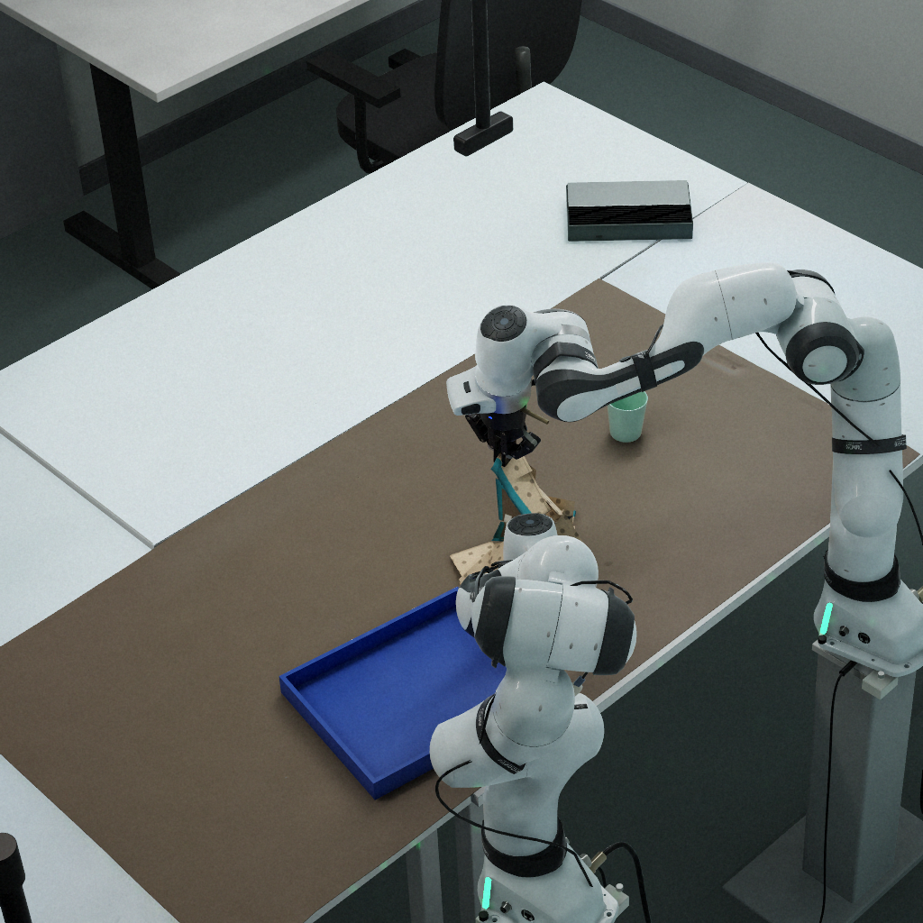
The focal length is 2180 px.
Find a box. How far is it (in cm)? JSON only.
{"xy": [653, 207], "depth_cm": 455.0}
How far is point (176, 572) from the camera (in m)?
3.816
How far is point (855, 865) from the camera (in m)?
4.050
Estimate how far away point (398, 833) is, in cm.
335.5
